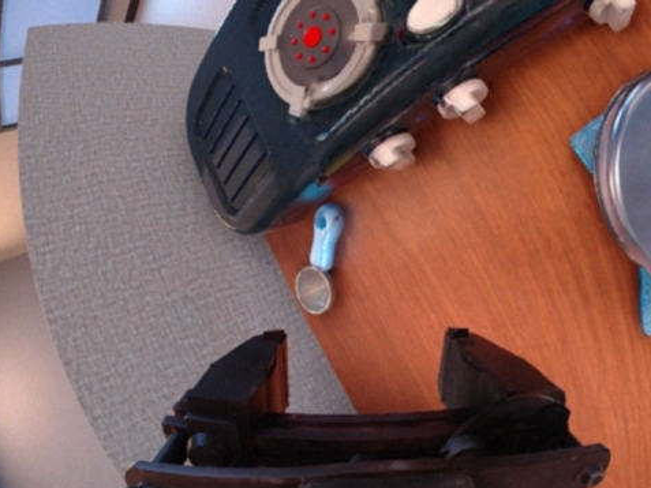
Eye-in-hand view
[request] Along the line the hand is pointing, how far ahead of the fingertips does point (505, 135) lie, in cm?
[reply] 5
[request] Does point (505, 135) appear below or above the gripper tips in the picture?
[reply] Above.
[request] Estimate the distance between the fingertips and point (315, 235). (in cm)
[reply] 13
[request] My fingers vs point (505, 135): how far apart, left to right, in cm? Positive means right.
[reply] 8
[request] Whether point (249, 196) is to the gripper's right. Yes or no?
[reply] No.
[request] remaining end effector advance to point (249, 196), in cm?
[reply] 12
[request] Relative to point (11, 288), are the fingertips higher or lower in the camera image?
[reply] Lower.
